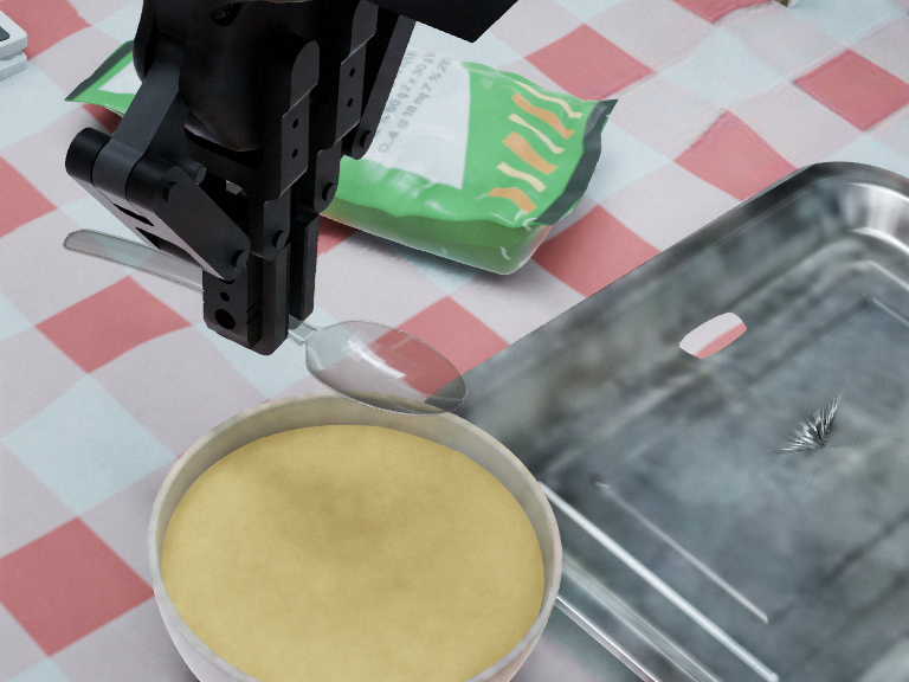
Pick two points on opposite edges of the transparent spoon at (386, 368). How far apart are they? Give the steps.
Actual size ≈ 4.4 cm
Edges: (305, 348), (466, 388)
Apparent size = sqrt((466 - 305)^2 + (388 - 348)^2) = 166 px
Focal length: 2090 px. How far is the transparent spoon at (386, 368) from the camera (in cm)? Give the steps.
Depth = focal length * actual size / apparent size = 2090 * 4.4 / 166 = 55.4 cm
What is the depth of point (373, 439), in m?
0.622
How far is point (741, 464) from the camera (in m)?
0.687
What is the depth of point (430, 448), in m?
0.622
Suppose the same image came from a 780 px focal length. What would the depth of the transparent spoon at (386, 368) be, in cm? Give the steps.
Depth = focal length * actual size / apparent size = 780 * 4.4 / 166 = 20.7 cm
